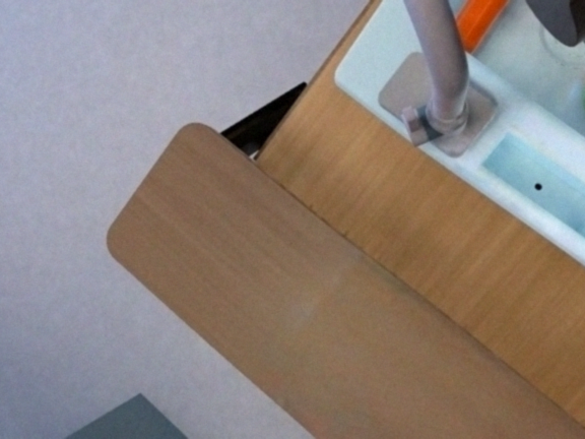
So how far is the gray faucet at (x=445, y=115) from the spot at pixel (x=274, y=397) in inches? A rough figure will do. 10 inches.
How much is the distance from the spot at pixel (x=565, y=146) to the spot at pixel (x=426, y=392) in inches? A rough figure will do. 8 inches.
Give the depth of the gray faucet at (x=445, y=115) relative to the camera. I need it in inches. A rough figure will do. 15 inches.
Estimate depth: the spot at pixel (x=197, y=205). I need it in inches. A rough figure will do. 19 inches.
